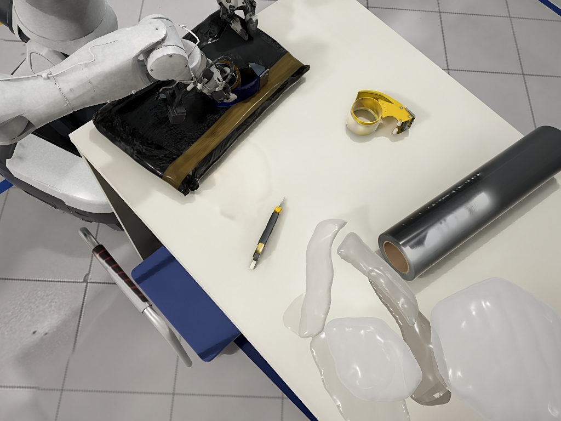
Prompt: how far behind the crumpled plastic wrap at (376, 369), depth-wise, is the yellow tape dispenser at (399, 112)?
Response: About 27.5 cm

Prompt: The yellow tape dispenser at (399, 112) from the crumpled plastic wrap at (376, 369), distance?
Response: About 60.8 cm

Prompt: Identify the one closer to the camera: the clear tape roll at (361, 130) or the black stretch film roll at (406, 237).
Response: The black stretch film roll

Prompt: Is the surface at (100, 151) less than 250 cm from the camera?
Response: Yes

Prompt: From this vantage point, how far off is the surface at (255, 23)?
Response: About 120.8 cm

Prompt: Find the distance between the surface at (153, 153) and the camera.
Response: About 109.2 cm

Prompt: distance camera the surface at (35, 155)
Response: About 173.0 cm

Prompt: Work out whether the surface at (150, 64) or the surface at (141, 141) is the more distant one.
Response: The surface at (141, 141)

